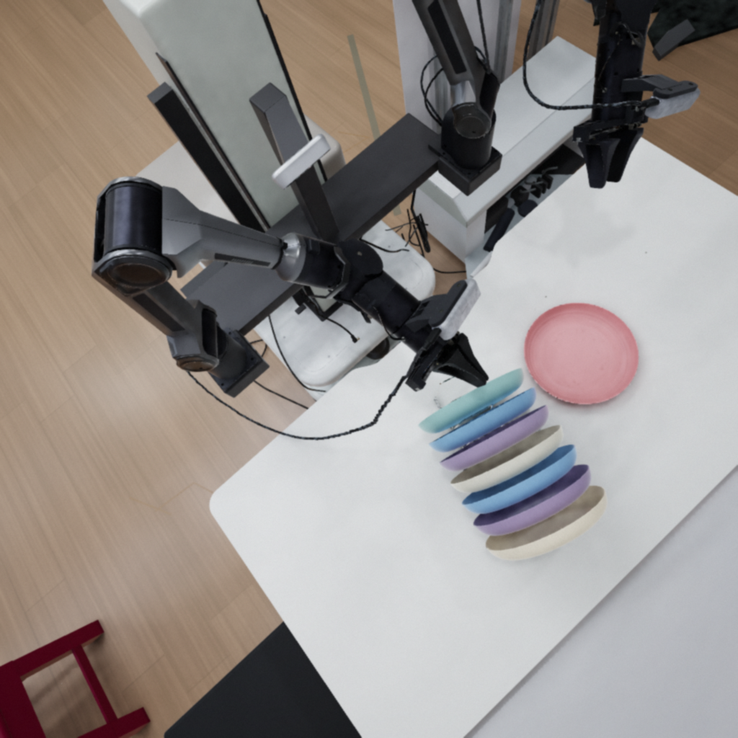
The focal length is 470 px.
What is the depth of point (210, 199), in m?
1.212
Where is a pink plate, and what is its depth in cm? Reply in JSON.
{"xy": [556, 347], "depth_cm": 90.3}
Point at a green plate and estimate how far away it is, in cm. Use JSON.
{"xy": [488, 392], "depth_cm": 70.5}
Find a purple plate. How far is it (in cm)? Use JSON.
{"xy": [498, 439], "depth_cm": 67.9}
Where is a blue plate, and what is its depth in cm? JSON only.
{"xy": [461, 436], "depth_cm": 70.7}
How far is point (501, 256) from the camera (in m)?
0.985
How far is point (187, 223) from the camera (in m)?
0.471
